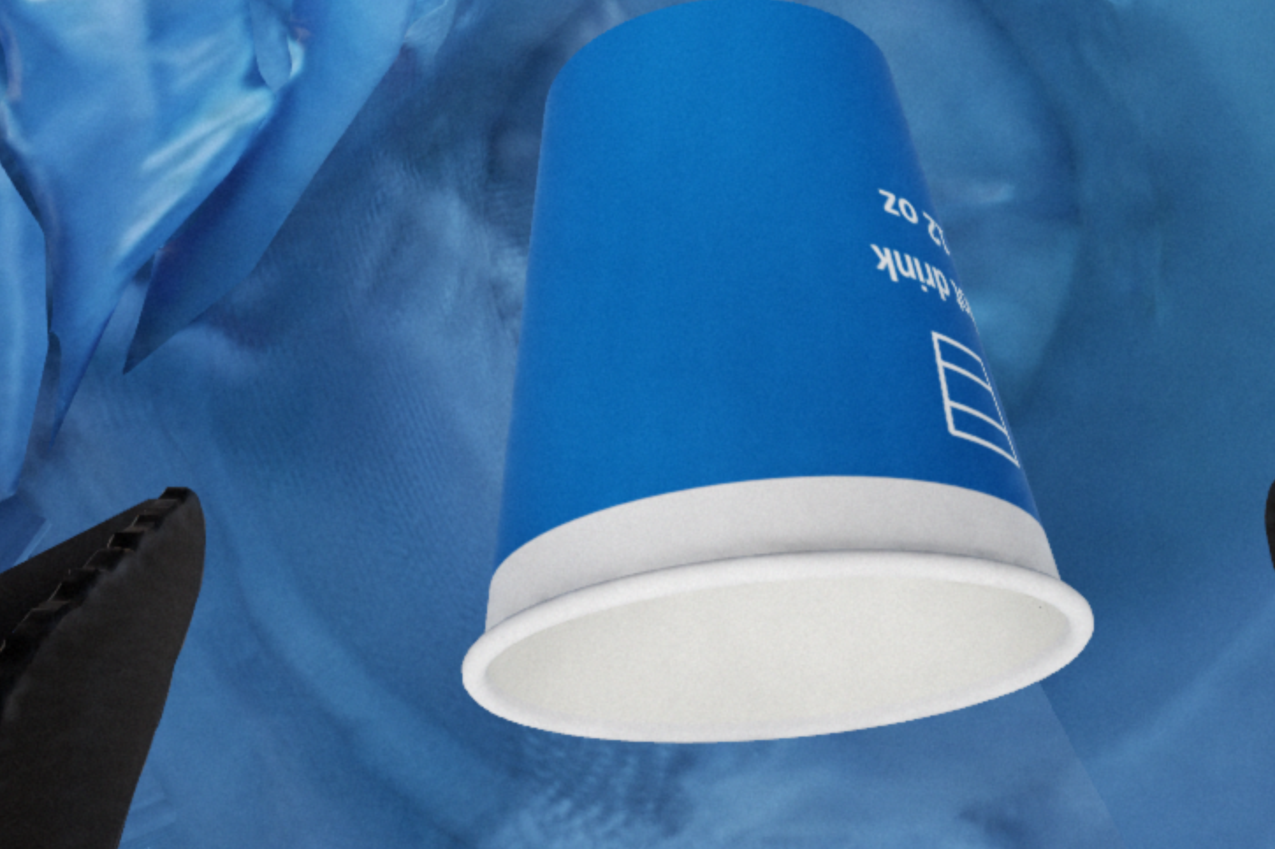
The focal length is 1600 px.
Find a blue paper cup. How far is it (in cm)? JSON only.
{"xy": [748, 443], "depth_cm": 19.9}
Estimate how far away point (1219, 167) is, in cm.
31.7
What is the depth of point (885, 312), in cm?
21.4
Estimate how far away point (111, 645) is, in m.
0.102
